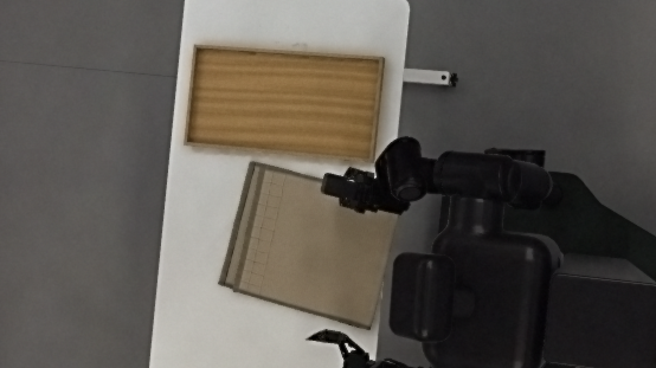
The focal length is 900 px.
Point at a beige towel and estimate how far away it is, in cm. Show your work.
Pixel: (277, 258)
Opposite edges: (233, 224), (386, 265)
Size in the image = sqrt((386 - 233)^2 + (265 - 224)^2) = 158 px
Real size ≈ 41.3 cm
Distance = focal length * real size / size in the image = 900 * 41.3 / 158 = 235.3 cm
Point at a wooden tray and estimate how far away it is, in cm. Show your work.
Pixel: (294, 107)
Opposite edges: (194, 93), (374, 109)
Size in the image = sqrt((374 - 194)^2 + (109 - 93)^2) = 181 px
Real size ≈ 47.7 cm
Distance = focal length * real size / size in the image = 900 * 47.7 / 181 = 237.2 cm
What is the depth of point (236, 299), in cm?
231.1
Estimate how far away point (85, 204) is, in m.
3.299
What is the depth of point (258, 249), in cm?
229.1
